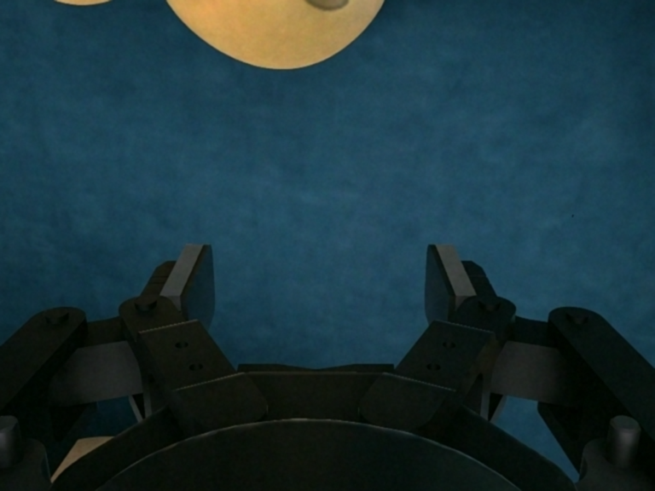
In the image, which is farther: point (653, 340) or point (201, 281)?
point (653, 340)

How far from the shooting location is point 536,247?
16.12 inches

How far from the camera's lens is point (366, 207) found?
1.355ft

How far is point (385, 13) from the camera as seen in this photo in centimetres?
35.8

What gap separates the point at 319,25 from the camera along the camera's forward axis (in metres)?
0.280

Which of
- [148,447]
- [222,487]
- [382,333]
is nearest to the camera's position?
[222,487]

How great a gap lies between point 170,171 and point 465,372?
320 millimetres

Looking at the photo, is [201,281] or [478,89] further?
[478,89]

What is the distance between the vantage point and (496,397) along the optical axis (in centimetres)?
16.6

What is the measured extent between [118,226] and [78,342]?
0.299 meters

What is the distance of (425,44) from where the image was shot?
0.363m

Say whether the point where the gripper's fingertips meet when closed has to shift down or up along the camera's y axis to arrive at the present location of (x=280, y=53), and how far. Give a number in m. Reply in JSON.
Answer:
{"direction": "up", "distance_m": 0.085}

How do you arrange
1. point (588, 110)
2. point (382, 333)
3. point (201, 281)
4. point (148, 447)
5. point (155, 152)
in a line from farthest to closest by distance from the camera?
1. point (382, 333)
2. point (155, 152)
3. point (588, 110)
4. point (201, 281)
5. point (148, 447)

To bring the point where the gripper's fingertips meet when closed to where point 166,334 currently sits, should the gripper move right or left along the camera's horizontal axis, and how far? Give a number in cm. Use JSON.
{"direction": "left", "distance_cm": 2.9}

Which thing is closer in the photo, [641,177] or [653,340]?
[641,177]

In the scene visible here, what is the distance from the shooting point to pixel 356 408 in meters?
0.129

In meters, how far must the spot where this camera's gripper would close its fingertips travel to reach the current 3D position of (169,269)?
0.043

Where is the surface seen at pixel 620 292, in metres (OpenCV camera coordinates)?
(0.167, 0.027, 0.416)

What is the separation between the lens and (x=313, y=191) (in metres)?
0.413

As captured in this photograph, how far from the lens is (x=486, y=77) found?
366 mm

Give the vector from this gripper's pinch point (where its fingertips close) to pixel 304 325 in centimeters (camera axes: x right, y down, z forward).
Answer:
(-1.2, 4.1, 25.1)

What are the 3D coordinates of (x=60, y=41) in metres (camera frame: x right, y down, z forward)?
(-0.144, -0.110, 0.391)

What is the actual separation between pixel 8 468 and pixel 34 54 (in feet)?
1.066

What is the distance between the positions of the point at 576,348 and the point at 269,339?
33.8 centimetres

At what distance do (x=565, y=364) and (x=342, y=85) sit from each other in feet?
0.823

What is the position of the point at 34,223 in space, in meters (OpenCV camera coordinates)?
(-0.182, -0.014, 0.453)

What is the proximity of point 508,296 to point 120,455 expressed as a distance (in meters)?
0.341
